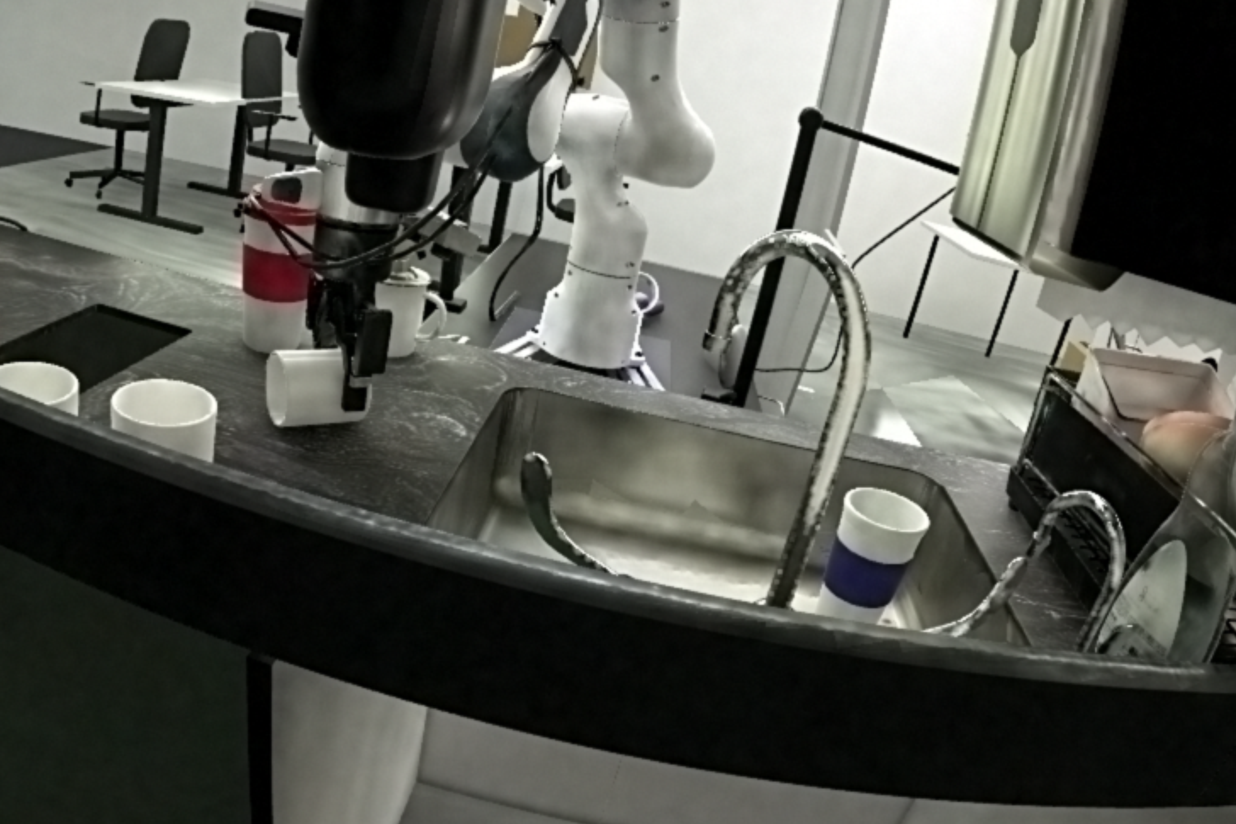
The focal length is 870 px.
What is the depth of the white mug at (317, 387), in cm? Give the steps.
True span ~ 6.8 cm
Endpoints: (316, 350), (319, 424)
Apparent span = sqrt((319 - 316)**2 + (424 - 350)**2) = 74 px
Depth = focal length * true span / apparent span = 870 * 6.8 / 74 = 79.9 cm
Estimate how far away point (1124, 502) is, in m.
0.65
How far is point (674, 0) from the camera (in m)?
1.11
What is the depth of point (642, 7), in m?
1.09
